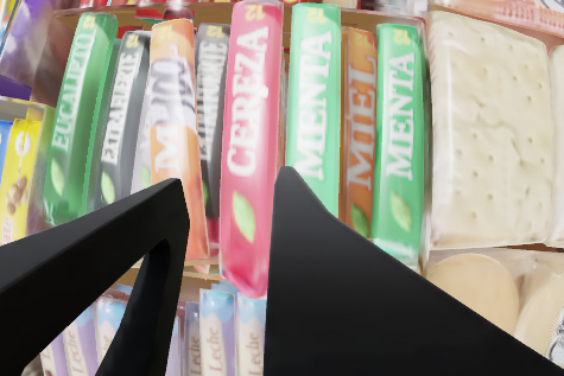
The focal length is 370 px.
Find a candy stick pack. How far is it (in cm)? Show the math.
Pixel: (255, 106)
Opposite edges: (222, 147), (277, 150)
Apparent size = √((277 − 222)² + (150 − 147)²) = 55 px
True size ≈ 1.8 cm
Depth = focal length × true size ÷ apparent size = 370 × 1.8 ÷ 55 = 12.1 cm
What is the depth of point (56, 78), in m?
0.168
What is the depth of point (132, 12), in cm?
15.5
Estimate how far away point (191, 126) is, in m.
0.128
